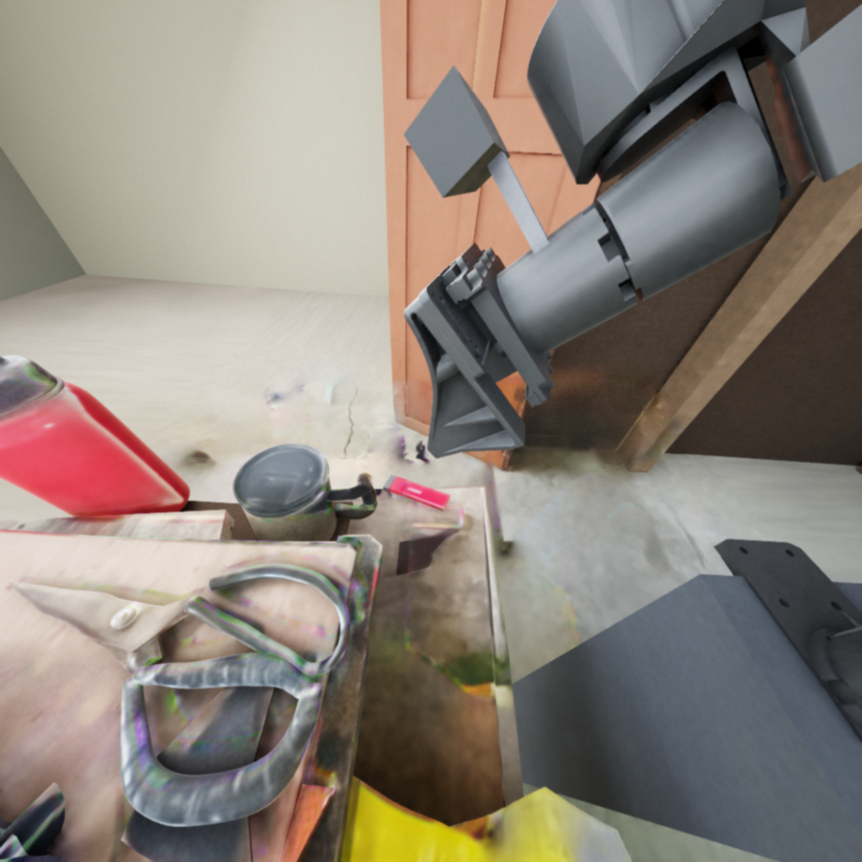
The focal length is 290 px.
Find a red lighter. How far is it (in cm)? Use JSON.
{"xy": [408, 492], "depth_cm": 43.6}
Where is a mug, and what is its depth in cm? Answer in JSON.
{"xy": [297, 526], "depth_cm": 31.2}
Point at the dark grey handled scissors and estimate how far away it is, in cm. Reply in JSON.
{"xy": [170, 799], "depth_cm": 12.4}
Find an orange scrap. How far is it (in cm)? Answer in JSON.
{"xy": [304, 817], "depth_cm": 13.5}
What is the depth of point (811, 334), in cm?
99.2
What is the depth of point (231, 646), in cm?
18.1
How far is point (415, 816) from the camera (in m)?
0.161
